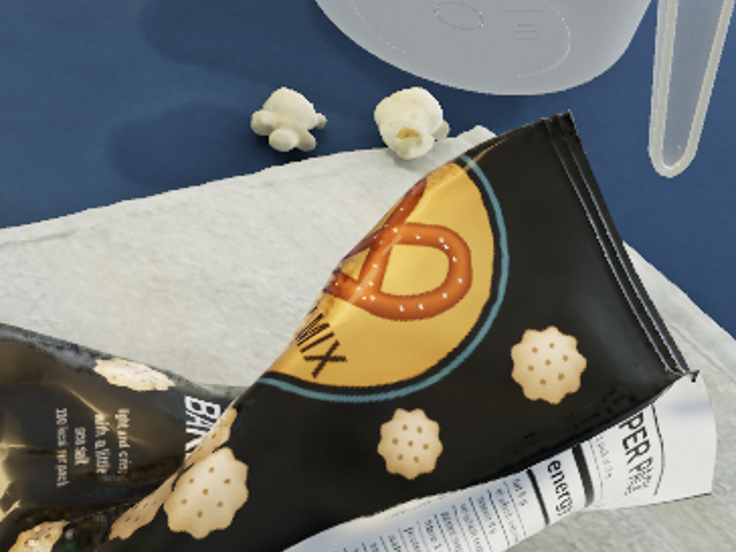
Quick sanity check: the spot at pixel (484, 366) more than 30 centimetres out from the camera? Answer yes or no. Yes
What's the depth of the black packet located at (324, 496) in this frame in cm? ~61.5 centimetres
In terms of distance from the camera, does the spot at pixel (431, 482) exceed the spot at pixel (286, 310)? Answer yes or no. No
